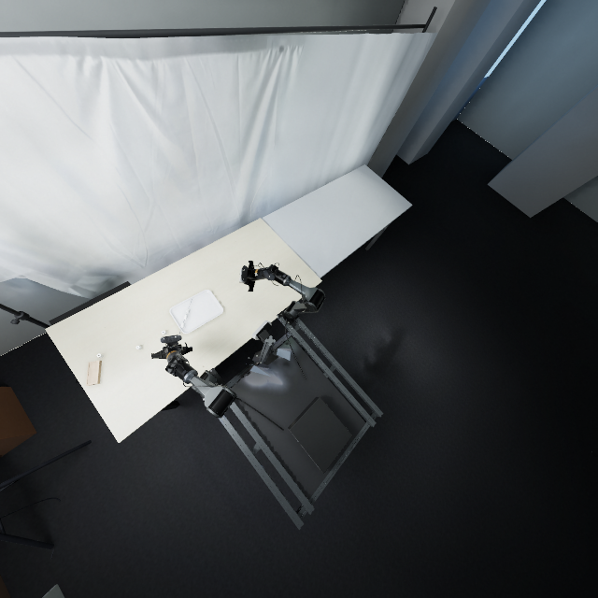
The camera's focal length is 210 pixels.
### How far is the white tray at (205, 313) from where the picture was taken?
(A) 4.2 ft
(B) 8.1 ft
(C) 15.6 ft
A

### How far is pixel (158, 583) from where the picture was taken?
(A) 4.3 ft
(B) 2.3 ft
A

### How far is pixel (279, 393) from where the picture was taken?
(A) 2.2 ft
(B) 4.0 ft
B

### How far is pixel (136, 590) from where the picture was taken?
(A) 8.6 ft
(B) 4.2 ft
B

